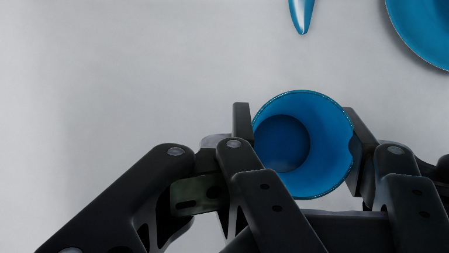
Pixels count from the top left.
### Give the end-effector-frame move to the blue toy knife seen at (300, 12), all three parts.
0.6 in right, then 1.3 in up, then 3.1 in forward

